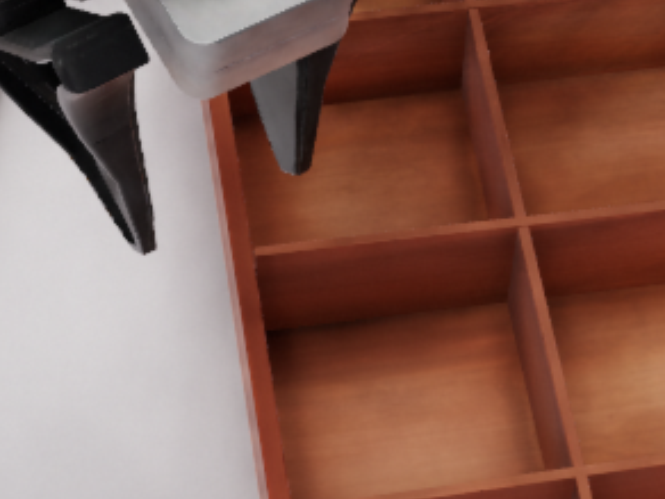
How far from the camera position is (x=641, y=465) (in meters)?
0.677

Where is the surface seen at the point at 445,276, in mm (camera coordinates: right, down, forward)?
(35, 8, 738)

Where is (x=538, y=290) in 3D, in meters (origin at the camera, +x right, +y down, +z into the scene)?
(0.061, 0.012, 0.707)

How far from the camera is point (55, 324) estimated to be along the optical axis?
76.5cm

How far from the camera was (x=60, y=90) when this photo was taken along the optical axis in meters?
0.556

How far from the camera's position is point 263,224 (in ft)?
2.531

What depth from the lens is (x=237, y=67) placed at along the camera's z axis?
509mm

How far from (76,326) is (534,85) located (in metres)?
0.172

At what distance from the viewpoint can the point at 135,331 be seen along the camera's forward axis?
764 millimetres

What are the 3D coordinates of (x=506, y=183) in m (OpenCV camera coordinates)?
(0.053, -0.020, 0.729)

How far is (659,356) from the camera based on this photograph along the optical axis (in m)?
0.746

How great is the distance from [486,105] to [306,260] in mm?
80

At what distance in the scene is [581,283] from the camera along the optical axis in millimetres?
753

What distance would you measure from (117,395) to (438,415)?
0.331 feet

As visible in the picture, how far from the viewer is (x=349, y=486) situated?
2.371ft

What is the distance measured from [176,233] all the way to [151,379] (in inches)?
2.13
